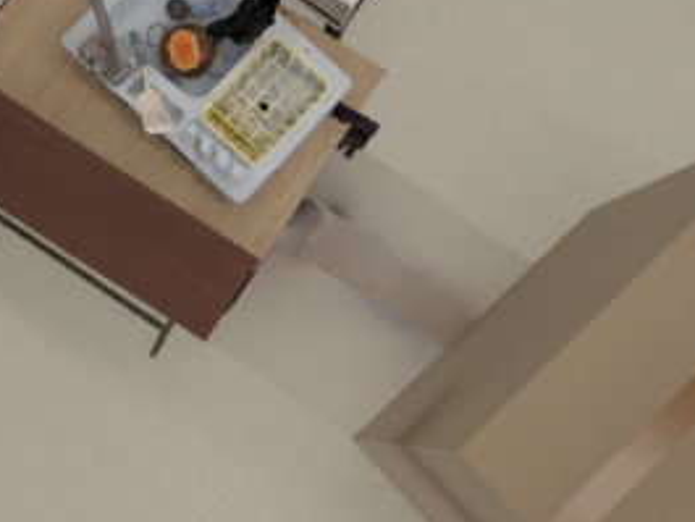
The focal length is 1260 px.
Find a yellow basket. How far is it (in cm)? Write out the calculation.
Pixel: (221, 135)
Edges: (225, 144), (306, 58)
Apparent span = √((306 − 225)² + (144 − 58)²) = 118 px
True span ≈ 18.8 cm
Distance from the camera = focal length × true span / apparent span = 1260 × 18.8 / 118 = 200.7 cm
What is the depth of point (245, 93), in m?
2.035
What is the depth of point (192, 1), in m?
2.061
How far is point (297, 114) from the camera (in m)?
1.976
